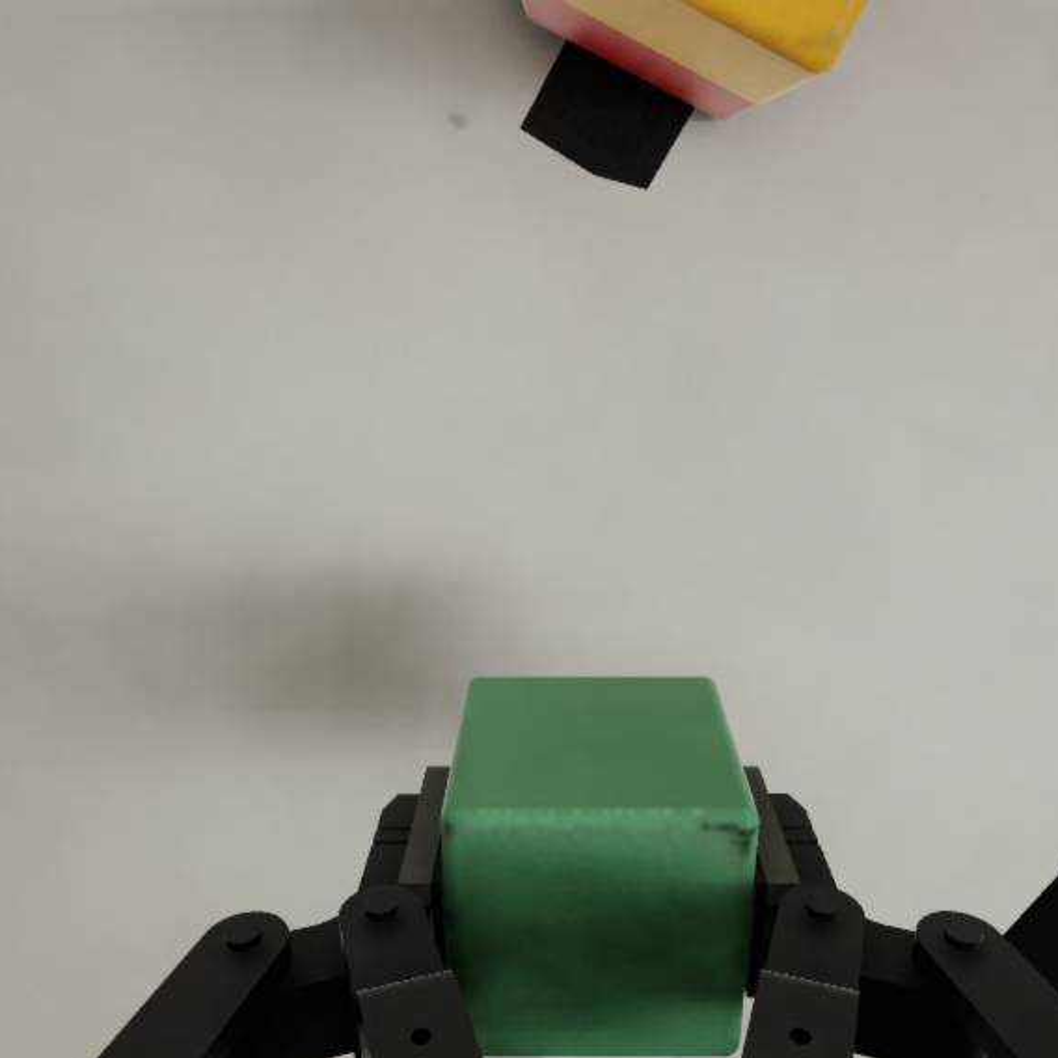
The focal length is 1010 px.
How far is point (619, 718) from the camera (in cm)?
17.5
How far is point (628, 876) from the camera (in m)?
0.151
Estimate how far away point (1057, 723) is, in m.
0.259
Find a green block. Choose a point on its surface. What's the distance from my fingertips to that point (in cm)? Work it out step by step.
Where the fingertips would meet: pixel (592, 821), depth ≈ 18.7 cm
Green block: pixel (576, 786), depth ≈ 15.4 cm
Forward = object depth − fingertip depth = 15.4 − 18.7 = -3.3 cm
Right of the fingertips ≈ -0.3 cm
Down from the fingertips ≈ -1.3 cm
Total distance = √(forward² + right² + down²) = √((-3.3)² + (-0.3)² + (-1.3)²) = 3.6 cm
